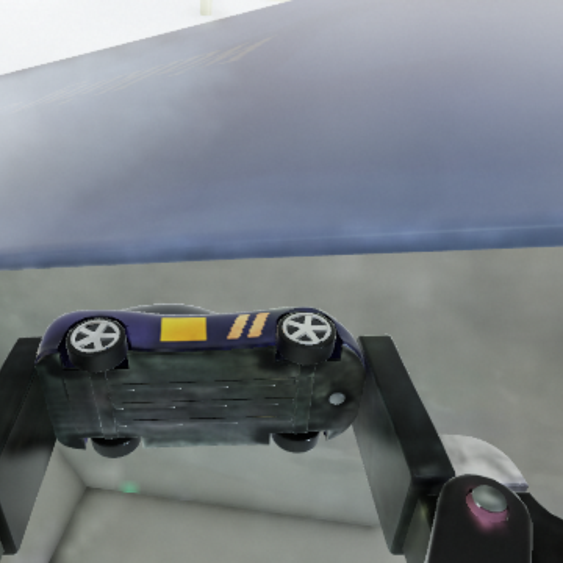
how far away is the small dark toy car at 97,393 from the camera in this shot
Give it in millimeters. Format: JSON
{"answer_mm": 103}
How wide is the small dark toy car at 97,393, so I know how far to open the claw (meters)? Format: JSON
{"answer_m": 0.03}
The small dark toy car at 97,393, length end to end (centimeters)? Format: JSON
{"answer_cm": 6}
